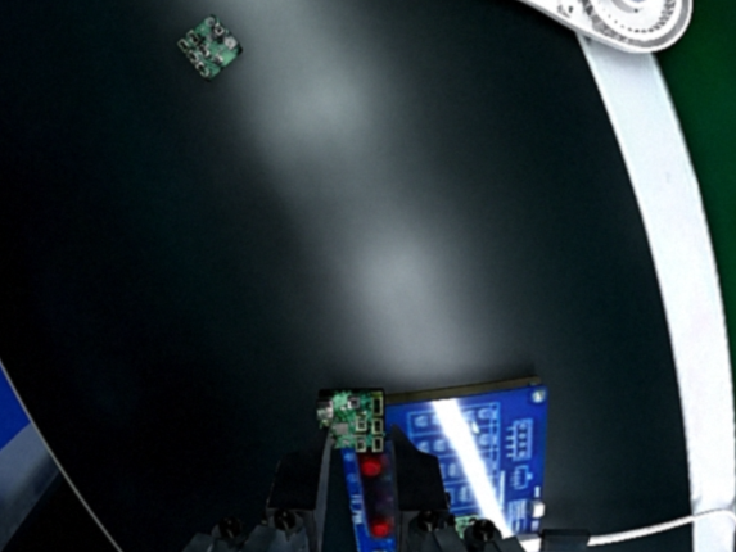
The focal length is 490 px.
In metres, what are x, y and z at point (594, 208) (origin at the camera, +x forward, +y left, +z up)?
(0.220, -0.109, 0.032)

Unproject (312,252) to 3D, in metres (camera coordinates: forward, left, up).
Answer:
(0.225, 0.025, 0.011)

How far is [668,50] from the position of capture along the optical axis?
0.20 metres

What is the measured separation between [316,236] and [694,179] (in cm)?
19.7

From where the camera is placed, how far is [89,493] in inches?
10.18

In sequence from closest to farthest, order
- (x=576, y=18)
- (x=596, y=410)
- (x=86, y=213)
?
1. (x=576, y=18)
2. (x=86, y=213)
3. (x=596, y=410)

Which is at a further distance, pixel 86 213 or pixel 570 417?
pixel 570 417

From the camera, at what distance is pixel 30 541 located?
9.55 inches

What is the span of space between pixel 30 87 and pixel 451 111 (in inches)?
8.68

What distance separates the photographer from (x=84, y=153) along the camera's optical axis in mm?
215

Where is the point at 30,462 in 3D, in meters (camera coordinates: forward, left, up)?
(0.309, 0.269, -0.150)

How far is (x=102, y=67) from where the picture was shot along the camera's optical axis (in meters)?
0.21

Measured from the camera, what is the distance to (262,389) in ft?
0.79

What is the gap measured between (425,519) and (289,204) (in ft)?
0.51

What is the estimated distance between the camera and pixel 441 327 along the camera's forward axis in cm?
23.2

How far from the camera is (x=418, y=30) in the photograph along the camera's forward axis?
20.3 cm

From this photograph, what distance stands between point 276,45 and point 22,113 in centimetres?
14.6

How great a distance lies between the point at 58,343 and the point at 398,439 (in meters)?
0.20

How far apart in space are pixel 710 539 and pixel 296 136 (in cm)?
39.2

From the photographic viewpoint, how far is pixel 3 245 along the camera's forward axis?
0.23 meters

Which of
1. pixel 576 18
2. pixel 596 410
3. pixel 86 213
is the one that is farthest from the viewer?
pixel 596 410

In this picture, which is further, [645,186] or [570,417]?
[570,417]

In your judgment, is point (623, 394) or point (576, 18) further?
point (623, 394)
